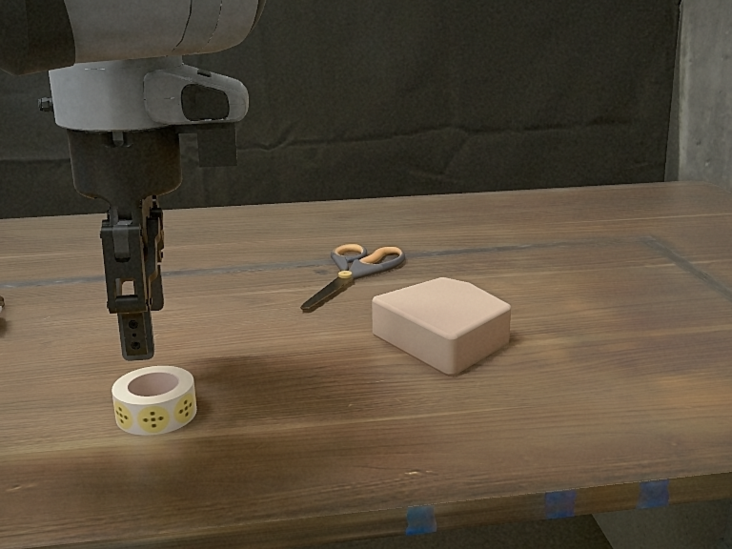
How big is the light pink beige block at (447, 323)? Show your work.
Actual span ≈ 11.6 cm
Endpoints: (389, 292), (497, 350)
Span in pixels = √((497 - 389)² + (350 - 292)²) = 123 px
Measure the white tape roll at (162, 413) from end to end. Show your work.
Actual span ≈ 6.2 cm
Endpoints: (114, 406), (195, 394)
Span in pixels = √((195 - 114)² + (406 - 394)²) = 82 px
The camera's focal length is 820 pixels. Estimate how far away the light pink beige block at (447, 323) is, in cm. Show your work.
Depth = focal length · actual span / span in pixels = 820 · 11.6 / 123 = 77.3 cm
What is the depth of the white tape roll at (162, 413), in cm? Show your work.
Depth = focal length · actual span / span in pixels = 820 · 6.2 / 82 = 62.0 cm
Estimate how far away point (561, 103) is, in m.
1.351
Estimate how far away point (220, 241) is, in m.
1.059
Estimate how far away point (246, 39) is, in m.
1.247
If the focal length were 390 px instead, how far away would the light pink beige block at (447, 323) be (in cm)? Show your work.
Depth = focal length · actual span / span in pixels = 390 · 11.6 / 123 = 36.8 cm
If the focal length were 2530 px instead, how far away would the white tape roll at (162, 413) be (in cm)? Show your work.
Depth = focal length · actual span / span in pixels = 2530 · 6.2 / 82 = 191.3 cm
